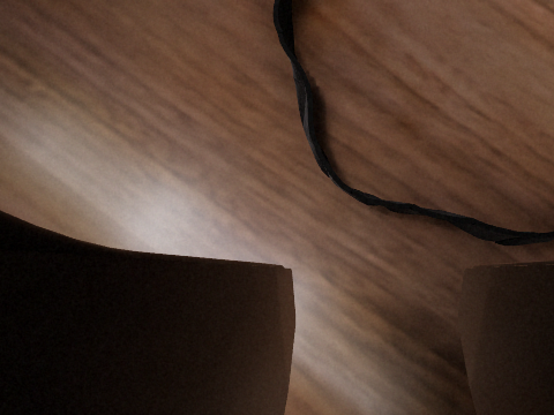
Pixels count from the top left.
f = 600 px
1. If the gripper moves 18 centimetres in the direction it points, is it still short of pixel (225,68), or not?
No
2. left or right for pixel (225,68)
Reply in plain English.
Relative to my fingers, pixel (225,68) is on my left.
3. Looking at the image, how far left or right of the fingertips is pixel (46,171)? Reply in plain English.
Taken left-right from the claw, pixel (46,171) is located 8.8 centimetres to the left.
4. How far is pixel (46,171) beyond where the jaws currently end, along the gripper axis? Reply in plain English.
The axial distance from the jaws to pixel (46,171) is 7.0 centimetres.
